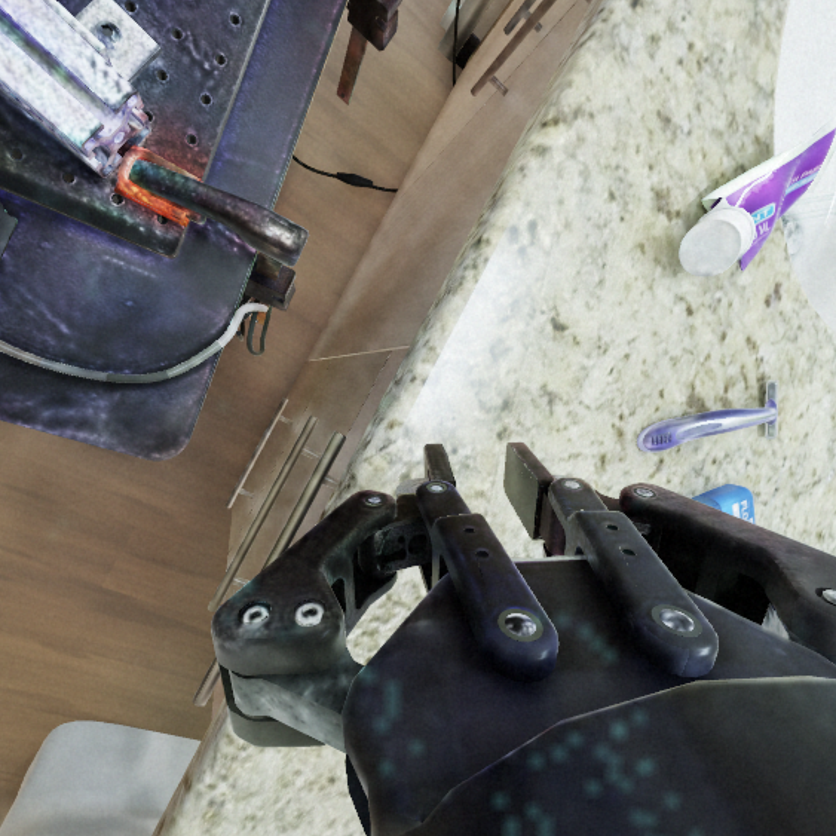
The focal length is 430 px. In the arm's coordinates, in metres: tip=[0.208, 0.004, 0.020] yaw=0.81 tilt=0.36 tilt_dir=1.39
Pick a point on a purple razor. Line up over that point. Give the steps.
Purple razor: at (714, 419)
Spot straight below the gripper: (419, 442)
Gap right in the image ≈ 0.194 m
Gap up in the image ≈ 0.004 m
Image right, in the arm's axes = (cos(yaw), sin(yaw)) = (cos(0.81), sin(0.81)) = (0.689, 0.724)
Image up, in the arm's axes = (-sin(yaw), cos(yaw)) = (-0.724, 0.689)
Move = gap right × image right + gap up × image up = 0.194 × (0.689, 0.724) + 0.004 × (-0.724, 0.689) = (0.131, 0.143) m
Goal = tip + move = (0.208, 0.004) + (0.131, 0.143) = (0.339, 0.147) m
Length of the move = √(0.131² + 0.143²) = 0.194 m
Lined up to begin with (within 0.02 m)? 0.194 ≥ 0.02, so no
